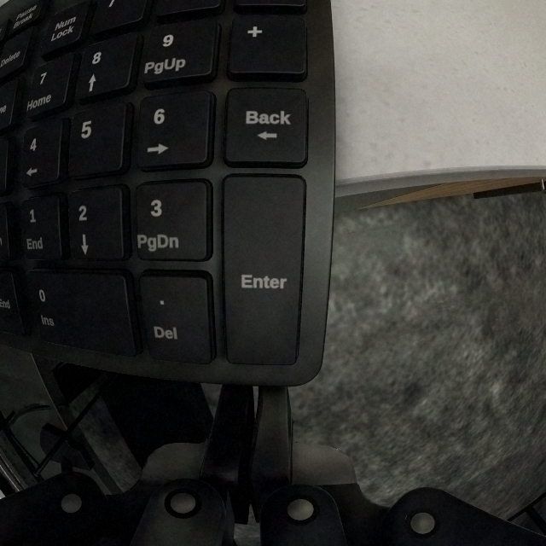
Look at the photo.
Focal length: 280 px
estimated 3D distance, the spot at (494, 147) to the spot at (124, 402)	108 centimeters
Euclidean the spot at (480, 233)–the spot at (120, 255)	126 centimeters
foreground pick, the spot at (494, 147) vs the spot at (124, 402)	the spot at (494, 147)
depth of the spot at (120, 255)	5 centimeters
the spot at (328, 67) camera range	5 centimeters
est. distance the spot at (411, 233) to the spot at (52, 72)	105 centimeters
